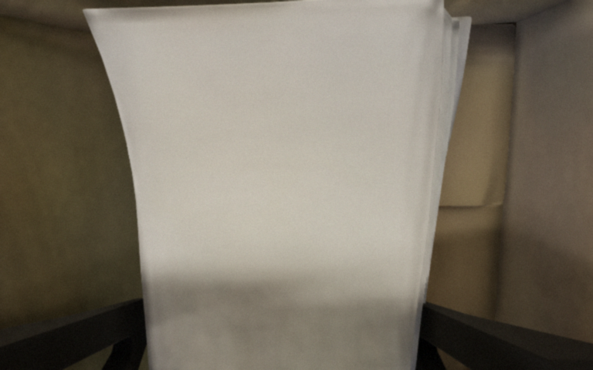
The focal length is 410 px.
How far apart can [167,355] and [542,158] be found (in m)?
0.137

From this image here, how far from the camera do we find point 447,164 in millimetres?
173

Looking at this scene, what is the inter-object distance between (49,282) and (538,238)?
0.518 ft

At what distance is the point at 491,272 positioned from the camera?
0.184m

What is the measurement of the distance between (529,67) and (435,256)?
0.086m

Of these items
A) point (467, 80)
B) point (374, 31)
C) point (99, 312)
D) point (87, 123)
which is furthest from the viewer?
point (467, 80)

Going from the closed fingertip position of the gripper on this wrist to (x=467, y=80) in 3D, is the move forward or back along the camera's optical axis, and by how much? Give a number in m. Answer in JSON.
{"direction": "forward", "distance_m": 0.023}

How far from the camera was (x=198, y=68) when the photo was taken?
9.5cm

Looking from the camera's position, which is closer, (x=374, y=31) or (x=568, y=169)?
(x=374, y=31)

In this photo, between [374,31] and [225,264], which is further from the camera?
[225,264]

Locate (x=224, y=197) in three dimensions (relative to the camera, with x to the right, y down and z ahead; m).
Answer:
(-0.020, 0.003, 0.112)

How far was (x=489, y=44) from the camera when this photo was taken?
16.1 centimetres

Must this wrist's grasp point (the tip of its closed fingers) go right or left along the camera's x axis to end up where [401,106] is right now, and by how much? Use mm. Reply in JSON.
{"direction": "right", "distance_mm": 31}

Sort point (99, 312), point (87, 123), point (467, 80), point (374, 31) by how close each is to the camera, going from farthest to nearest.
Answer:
point (467, 80) → point (87, 123) → point (99, 312) → point (374, 31)

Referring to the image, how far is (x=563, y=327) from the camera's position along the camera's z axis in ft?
0.412

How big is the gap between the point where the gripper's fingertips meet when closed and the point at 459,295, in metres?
0.094

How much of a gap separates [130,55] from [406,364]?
0.110 metres

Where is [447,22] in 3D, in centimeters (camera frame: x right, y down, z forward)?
(3.2, -3.5, 8.8)

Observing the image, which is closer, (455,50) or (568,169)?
(455,50)

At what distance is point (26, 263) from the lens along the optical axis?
0.373ft

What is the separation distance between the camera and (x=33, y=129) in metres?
0.116

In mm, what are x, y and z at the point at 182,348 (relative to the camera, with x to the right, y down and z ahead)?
(-34, 50, 125)

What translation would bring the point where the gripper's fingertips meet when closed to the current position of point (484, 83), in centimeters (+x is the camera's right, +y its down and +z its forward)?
(8.1, -8.5, 2.2)

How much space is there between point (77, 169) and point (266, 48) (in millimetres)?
81

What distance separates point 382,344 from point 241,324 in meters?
0.041

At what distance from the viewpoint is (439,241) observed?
18.4cm

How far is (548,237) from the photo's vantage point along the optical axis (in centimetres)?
13.4
